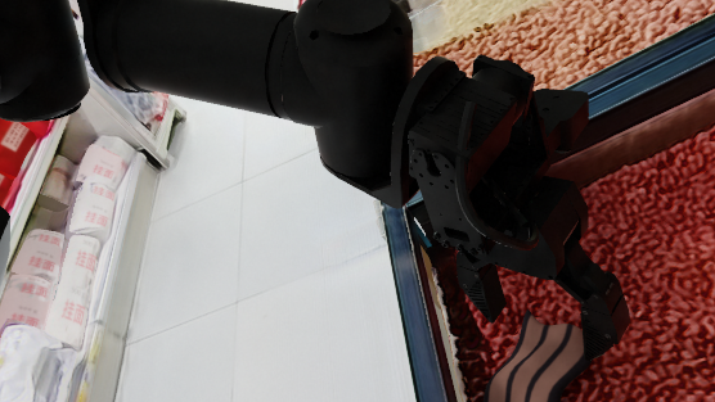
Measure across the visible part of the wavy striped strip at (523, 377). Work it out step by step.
True size ≈ 6.2 cm
Edges: (501, 367), (561, 396)
Size in pixels = √((561 - 501)² + (396 - 367)²) = 67 px
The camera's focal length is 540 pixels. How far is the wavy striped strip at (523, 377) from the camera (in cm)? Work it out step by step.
Distance from the camera = focal length · true size / size in pixels = 540 · 6.2 / 67 = 50.0 cm
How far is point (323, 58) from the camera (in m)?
0.329
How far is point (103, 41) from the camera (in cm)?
38.6
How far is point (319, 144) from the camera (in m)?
0.412
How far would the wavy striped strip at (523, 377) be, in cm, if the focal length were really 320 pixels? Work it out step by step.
Distance from the camera = focal length · true size / size in pixels = 320 · 6.2 / 67 = 29.6 cm
